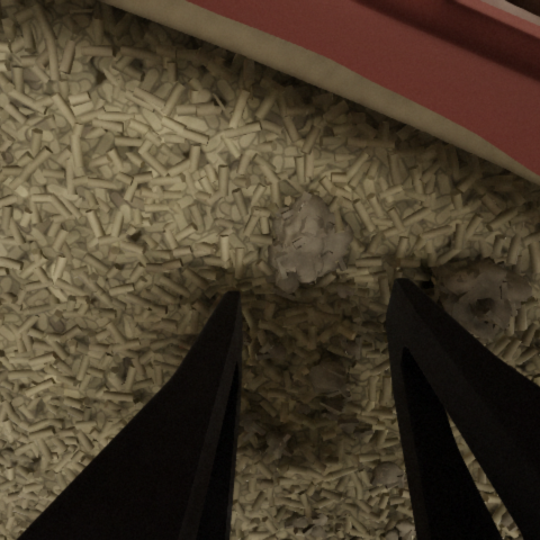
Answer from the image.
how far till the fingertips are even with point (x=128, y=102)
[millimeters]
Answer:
Estimated 33 mm.
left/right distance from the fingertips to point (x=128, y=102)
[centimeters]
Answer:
Estimate: 4.3 cm to the left.
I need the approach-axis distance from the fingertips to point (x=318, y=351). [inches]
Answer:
Around 0.3 in forward.
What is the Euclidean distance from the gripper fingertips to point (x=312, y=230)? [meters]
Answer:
Close to 0.017 m.
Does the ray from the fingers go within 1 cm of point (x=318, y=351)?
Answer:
no
